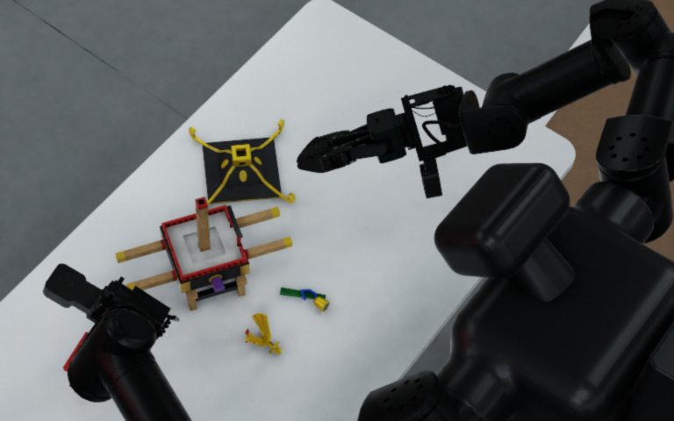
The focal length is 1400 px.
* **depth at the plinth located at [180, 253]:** 2.27 meters
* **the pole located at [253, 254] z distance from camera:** 2.28 meters
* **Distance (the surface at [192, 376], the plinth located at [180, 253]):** 0.20 meters
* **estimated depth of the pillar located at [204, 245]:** 2.26 meters
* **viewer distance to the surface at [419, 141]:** 2.22 meters
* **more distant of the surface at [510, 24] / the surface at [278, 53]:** The surface at [510, 24]
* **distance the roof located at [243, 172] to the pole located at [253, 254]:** 0.19 meters
